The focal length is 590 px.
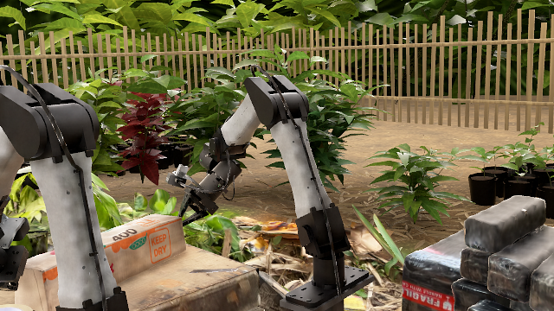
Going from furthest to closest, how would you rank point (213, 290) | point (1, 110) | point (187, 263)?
point (187, 263) → point (213, 290) → point (1, 110)

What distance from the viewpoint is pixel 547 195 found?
258.6 centimetres

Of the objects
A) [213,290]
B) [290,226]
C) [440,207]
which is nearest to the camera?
[213,290]

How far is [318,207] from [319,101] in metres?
1.622

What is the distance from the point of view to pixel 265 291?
150.3 cm

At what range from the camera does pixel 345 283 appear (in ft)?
3.798

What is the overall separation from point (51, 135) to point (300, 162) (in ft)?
1.807

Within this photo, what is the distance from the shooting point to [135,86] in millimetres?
2675

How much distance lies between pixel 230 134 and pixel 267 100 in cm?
20.7

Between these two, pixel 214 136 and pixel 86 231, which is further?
pixel 214 136

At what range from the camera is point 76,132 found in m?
0.758

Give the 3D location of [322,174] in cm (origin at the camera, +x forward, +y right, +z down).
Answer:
(256.7, 19.7, 8.1)

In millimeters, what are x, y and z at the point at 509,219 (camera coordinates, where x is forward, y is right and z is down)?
(1423, 559, 155)

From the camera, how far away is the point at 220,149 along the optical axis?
1.404m

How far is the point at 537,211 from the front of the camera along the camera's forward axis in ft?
5.084

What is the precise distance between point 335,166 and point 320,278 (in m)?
1.537

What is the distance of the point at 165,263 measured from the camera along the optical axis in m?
1.345

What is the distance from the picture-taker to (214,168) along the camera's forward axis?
1448mm

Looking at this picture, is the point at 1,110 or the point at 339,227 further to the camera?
the point at 339,227

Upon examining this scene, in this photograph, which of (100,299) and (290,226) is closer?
(100,299)

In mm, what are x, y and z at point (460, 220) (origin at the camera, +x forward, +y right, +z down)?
(2536, 785, 280)

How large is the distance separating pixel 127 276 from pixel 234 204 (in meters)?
1.270

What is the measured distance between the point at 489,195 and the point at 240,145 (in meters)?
1.769
